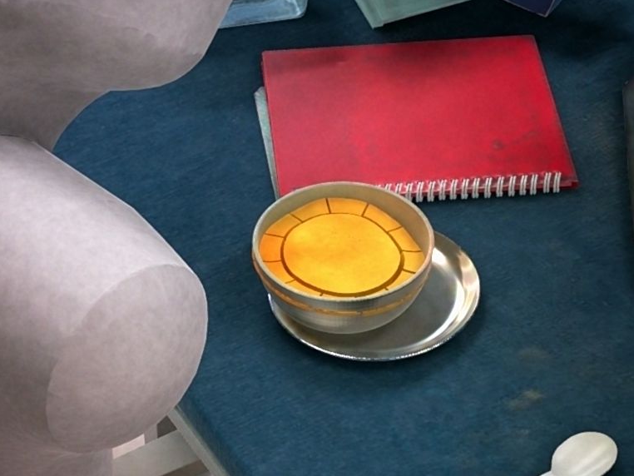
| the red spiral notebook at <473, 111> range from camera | 1.58 m |
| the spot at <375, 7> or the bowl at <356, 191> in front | The bowl at <356, 191> |
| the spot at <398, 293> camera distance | 1.37 m |
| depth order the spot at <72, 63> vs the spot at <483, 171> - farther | The spot at <483, 171> |
